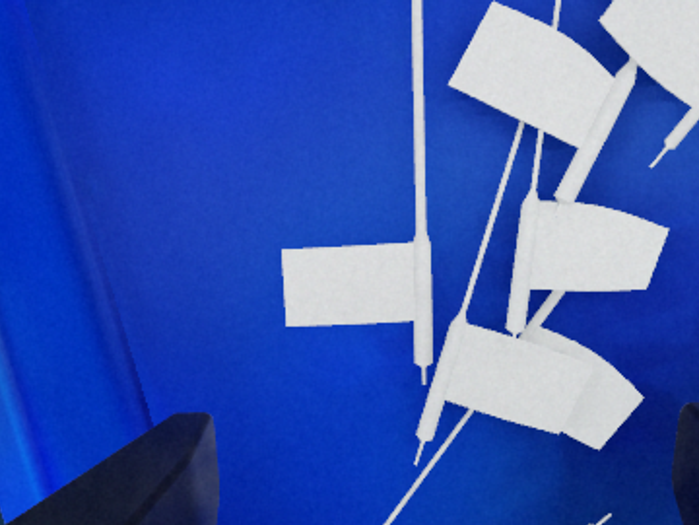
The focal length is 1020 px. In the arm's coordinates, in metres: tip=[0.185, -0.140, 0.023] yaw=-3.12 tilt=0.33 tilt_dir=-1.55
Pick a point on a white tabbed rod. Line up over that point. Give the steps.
White tabbed rod: pixel (466, 356)
Going straight down, the gripper lands at: (404, 360)
Offset right in the image ≈ 0.012 m
Offset up in the image ≈ 0.001 m
Image right, in the arm's axes = (cos(yaw), sin(yaw)) = (cos(-3.12), sin(-3.12)) = (-1.000, -0.022)
Image up, in the arm's axes = (-sin(yaw), cos(yaw)) = (0.022, -1.000)
Move = offset right × image right + offset up × image up = 0.012 × (-1.000, -0.022) + 0.001 × (0.022, -1.000) = (-0.012, -0.001) m
New position = tip + move = (0.185, -0.140) + (-0.012, -0.001) = (0.173, -0.141) m
Length of the move = √((-0.012)² + (-0.001)²) = 0.012 m
Lined up before the move (within 0.02 m)? 0.012 < 0.02, so yes
